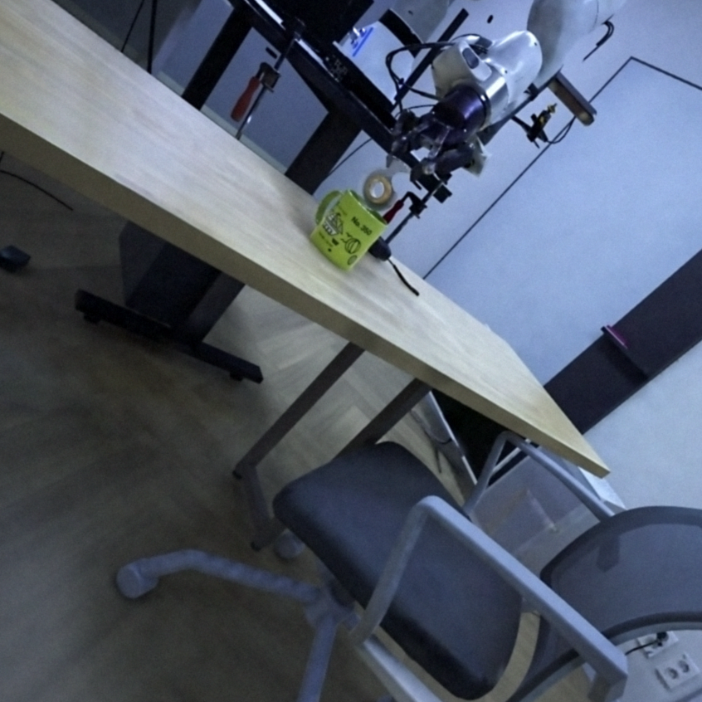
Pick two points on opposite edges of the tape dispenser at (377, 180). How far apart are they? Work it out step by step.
Physical size ≈ 5.6 cm
Endpoints: (362, 173), (394, 189)
Size in pixels = √((394 - 362)² + (189 - 173)²) = 36 px
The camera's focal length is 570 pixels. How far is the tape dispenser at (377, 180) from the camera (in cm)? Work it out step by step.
Depth = focal length · physical size / size in pixels = 570 · 5.6 / 36 = 88.7 cm
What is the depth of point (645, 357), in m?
2.36
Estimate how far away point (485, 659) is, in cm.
83.2
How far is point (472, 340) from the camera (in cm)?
130.0
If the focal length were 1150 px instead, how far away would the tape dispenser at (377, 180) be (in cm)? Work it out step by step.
Depth = focal length · physical size / size in pixels = 1150 · 5.6 / 36 = 178.9 cm
